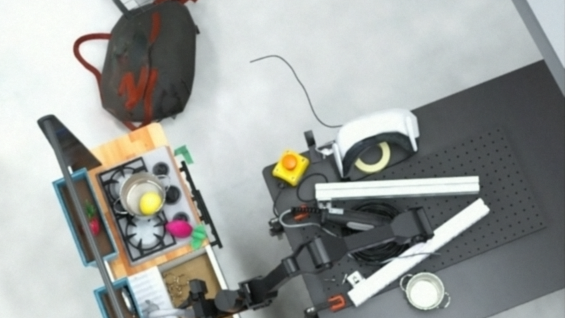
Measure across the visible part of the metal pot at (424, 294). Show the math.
True size ≈ 9.7 cm
Opposite edges: (409, 300), (441, 282)
Size in pixels = √((441 − 409)² + (300 − 282)²) = 37 px
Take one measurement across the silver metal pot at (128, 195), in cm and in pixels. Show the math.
True size ≈ 13.3 cm
Opposite edges: (136, 218), (147, 172)
Size in pixels = √((147 − 136)² + (218 − 172)²) = 47 px
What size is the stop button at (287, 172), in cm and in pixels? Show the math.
True size ≈ 10.4 cm
Opposite edges: (279, 187), (299, 154)
Size in pixels = √((299 − 279)² + (187 − 154)²) = 39 px
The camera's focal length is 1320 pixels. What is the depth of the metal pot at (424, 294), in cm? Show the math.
Distance from the camera = focal length × true size ÷ size in pixels = 1320 × 9.7 ÷ 37 = 346.1 cm
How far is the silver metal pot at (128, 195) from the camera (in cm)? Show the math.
Distance from the camera = focal length × true size ÷ size in pixels = 1320 × 13.3 ÷ 47 = 373.5 cm
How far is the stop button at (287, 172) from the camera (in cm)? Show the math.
Distance from the camera = focal length × true size ÷ size in pixels = 1320 × 10.4 ÷ 39 = 352.0 cm
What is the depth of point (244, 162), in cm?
436.6
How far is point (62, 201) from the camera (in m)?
3.64
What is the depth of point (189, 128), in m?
4.41
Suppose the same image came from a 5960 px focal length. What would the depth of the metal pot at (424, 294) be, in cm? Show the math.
Distance from the camera = focal length × true size ÷ size in pixels = 5960 × 9.7 ÷ 37 = 1562.5 cm
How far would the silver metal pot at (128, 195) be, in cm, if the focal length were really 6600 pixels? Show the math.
Distance from the camera = focal length × true size ÷ size in pixels = 6600 × 13.3 ÷ 47 = 1867.7 cm
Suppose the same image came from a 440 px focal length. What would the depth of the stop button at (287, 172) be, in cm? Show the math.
Distance from the camera = focal length × true size ÷ size in pixels = 440 × 10.4 ÷ 39 = 117.3 cm
